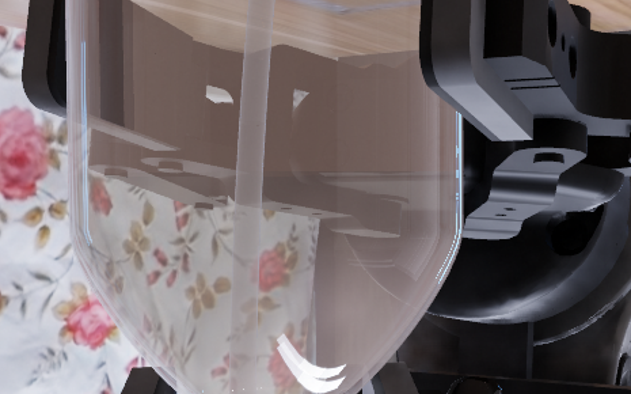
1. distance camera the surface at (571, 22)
5.5 in.
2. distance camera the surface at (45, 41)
5.7 in.
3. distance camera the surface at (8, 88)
31.8 in.
